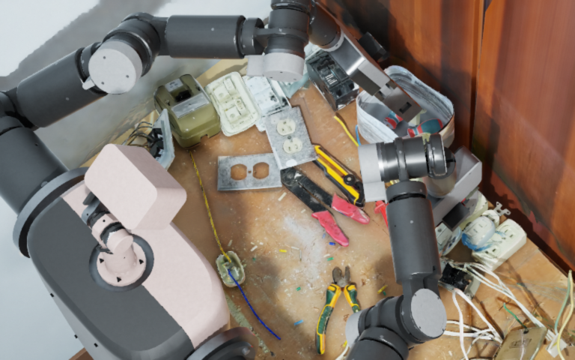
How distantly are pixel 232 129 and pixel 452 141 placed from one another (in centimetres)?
40.1

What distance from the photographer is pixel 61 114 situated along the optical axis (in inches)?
93.53

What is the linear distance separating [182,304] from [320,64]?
821mm

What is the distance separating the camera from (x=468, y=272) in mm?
2561

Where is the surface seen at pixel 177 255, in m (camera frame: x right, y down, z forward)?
(-0.151, 0.104, 2.149)

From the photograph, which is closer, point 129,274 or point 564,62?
point 129,274

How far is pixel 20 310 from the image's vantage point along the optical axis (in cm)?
311.0

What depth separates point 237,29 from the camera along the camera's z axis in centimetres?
230.4

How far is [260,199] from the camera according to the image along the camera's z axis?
109.59 inches

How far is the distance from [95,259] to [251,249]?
1.993 feet

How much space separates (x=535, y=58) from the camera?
2.391 metres

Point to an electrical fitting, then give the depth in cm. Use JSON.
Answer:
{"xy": [234, 264], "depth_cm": 272.3}

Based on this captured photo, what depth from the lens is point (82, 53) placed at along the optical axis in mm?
2329

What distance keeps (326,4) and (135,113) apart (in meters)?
0.423

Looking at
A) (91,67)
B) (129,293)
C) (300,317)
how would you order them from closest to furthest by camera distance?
(129,293), (91,67), (300,317)

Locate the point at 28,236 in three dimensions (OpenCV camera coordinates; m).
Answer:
(-0.365, 0.080, 2.192)

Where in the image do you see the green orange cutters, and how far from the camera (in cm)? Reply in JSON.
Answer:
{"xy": [345, 288], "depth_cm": 266.4}

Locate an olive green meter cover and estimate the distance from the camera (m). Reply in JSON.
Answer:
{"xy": [186, 124], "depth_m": 2.802}

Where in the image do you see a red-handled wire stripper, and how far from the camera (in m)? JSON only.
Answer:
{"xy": [326, 218], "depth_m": 2.741}

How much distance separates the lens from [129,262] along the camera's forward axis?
2.127 meters

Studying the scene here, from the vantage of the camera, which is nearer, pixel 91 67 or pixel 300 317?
pixel 91 67
